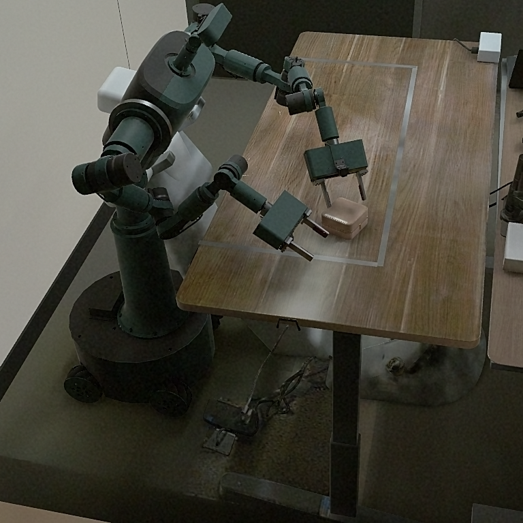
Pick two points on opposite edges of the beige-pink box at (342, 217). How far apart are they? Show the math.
True size ~ 11.9 cm
Edge pixels: (323, 211), (365, 226)
Size in the image = sqrt((365 - 323)**2 + (226 - 211)**2) = 45 px
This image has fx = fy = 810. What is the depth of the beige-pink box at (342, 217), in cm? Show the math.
Depth = focal length * true size / size in the image = 810 * 11.9 / 45 = 214.2 cm
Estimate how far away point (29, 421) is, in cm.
282.0
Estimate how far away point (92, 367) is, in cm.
274.2
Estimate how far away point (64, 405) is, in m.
2.866
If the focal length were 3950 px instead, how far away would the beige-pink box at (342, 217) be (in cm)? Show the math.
Depth = focal length * true size / size in the image = 3950 * 11.9 / 45 = 1044.6 cm
